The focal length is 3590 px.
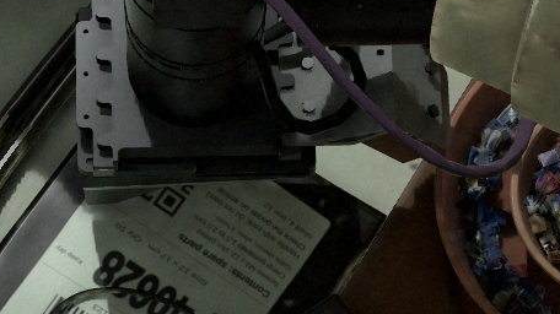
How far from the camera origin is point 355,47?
59.56 inches

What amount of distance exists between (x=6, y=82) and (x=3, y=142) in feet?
0.109

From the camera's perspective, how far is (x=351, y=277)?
61.82 inches

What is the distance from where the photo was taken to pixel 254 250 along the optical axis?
1.603 metres

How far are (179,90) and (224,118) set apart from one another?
3.7cm

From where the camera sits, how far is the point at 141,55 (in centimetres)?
146.4

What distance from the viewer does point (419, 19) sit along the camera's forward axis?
142.4 centimetres

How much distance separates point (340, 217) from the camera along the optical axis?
1.611 m

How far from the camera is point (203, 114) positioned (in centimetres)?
149.2

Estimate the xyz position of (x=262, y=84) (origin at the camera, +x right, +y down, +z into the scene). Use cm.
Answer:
(-0.7, -3.0, 147.3)

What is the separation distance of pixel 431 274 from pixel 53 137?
7.38 inches

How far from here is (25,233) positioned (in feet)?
5.262

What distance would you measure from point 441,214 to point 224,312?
0.112m

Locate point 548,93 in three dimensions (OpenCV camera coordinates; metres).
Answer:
(0.091, -0.021, 1.224)

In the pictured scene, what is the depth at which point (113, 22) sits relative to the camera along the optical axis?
152.3cm

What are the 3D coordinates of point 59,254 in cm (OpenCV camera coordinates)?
(-9.8, 4.4, 160.0)
